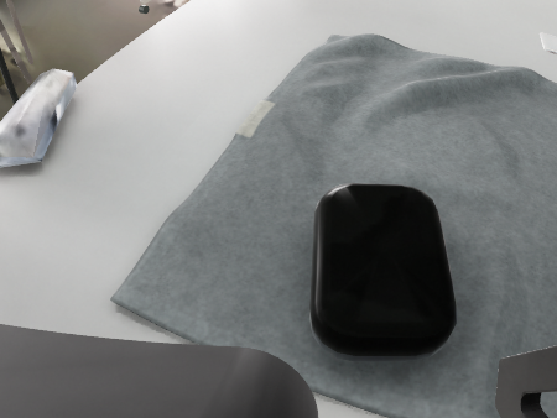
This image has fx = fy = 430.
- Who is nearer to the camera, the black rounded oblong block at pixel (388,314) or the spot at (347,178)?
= black rounded oblong block at pixel (388,314)
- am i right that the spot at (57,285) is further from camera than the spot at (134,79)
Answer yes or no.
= No.
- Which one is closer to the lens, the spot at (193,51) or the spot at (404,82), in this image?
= spot at (404,82)
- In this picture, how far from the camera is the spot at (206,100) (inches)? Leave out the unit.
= 13.7
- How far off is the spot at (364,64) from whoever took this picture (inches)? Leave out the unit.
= 14.4
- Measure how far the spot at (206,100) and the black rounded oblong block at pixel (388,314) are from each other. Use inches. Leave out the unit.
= 9.7
